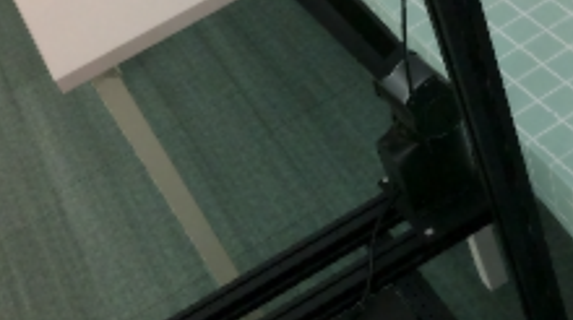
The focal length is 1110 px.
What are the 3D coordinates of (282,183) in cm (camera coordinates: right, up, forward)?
(-0.8, -5.2, 243.7)

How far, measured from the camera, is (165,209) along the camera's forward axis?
2510mm

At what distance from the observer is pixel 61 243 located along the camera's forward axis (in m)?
2.55

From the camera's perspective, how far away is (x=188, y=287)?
7.585ft

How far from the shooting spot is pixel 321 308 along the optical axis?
3.892 ft

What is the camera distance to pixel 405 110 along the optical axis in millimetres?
1121

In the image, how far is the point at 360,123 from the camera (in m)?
2.49

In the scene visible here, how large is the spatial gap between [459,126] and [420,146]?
49 millimetres

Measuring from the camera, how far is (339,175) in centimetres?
239.2

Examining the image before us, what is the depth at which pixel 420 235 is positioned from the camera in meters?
1.19

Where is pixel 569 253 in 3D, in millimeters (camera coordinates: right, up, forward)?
(528, -175, 2025)

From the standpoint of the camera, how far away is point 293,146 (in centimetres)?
251.1

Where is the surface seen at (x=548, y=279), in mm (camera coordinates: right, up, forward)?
(231, -106, 956)
